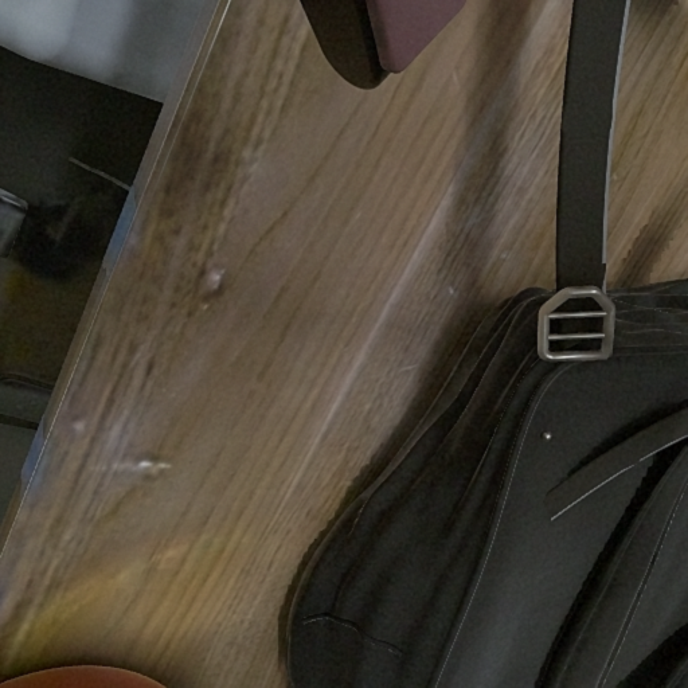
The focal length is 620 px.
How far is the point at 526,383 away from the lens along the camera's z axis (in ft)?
0.75

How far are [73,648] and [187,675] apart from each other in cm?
6.6

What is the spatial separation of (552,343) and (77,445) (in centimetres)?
18.7

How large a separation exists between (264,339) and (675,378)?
0.560ft

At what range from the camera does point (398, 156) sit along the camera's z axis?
241 mm

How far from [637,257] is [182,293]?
227mm

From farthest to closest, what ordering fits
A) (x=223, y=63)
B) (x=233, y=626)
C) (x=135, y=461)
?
(x=233, y=626) > (x=135, y=461) > (x=223, y=63)

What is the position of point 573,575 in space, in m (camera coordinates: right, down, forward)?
(0.111, 0.112, 0.301)

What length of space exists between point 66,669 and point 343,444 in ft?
0.51

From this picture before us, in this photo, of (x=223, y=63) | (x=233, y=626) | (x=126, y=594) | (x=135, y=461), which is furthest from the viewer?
(x=233, y=626)

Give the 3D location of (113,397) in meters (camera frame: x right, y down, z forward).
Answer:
(-0.088, 0.020, 0.240)

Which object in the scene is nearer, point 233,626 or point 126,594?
point 126,594

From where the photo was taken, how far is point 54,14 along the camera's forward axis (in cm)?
51.2

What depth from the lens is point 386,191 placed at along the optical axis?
0.805 feet

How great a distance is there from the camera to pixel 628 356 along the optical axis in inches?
9.55

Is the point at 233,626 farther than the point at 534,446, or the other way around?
the point at 233,626

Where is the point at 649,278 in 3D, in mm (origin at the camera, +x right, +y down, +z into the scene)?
(161, -34, 328)

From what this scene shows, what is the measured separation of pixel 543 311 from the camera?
217 mm

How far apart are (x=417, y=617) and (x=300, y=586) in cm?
7.2

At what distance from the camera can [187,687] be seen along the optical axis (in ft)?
1.08

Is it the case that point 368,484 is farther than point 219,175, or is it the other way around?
point 368,484

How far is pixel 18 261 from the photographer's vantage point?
101.7 cm

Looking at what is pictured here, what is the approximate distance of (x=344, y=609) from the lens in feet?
0.94
